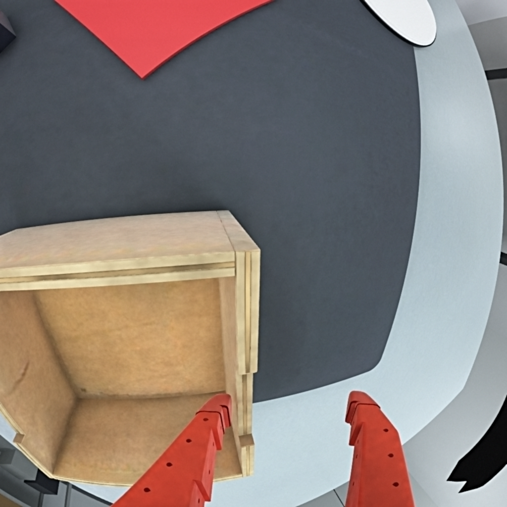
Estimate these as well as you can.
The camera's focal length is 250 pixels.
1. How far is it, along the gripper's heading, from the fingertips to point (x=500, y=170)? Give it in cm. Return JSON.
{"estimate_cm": 15.5}
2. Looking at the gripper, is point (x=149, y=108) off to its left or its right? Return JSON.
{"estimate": "left"}
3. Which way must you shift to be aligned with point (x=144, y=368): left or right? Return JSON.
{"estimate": "left"}
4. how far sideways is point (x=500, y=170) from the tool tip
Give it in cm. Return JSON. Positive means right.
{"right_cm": 32.3}
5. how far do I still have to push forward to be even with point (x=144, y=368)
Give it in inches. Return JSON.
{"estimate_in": 1.7}
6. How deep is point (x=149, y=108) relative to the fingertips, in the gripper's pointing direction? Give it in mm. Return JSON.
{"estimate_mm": 43}
